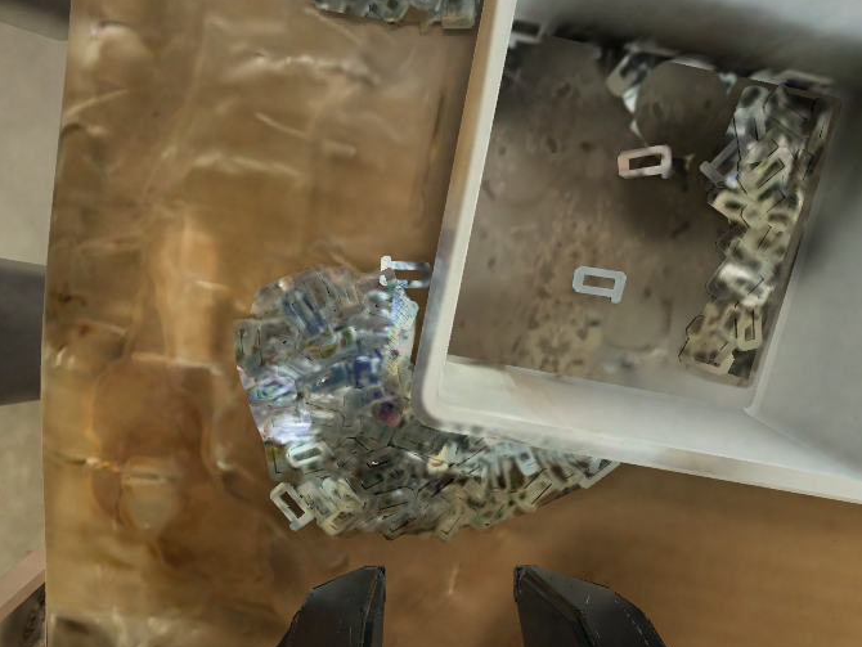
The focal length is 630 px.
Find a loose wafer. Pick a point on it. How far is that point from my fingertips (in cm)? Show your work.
Where the fingertips would meet: pixel (449, 579), depth ≈ 9.8 cm
Loose wafer: pixel (578, 278), depth ≈ 14.0 cm
Forward = object depth − fingertip depth = 14.0 − 9.8 = 4.2 cm
Right of the fingertips ≈ 3.0 cm
Down from the fingertips ≈ -5.3 cm
Total distance = √(forward² + right² + down²) = √(4.2² + 3.0² + (-5.3)²) = 7.4 cm
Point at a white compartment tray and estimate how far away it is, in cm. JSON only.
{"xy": [560, 365], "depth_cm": 14.6}
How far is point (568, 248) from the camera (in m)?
0.141
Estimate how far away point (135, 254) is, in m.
0.141
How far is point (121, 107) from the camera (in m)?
0.135
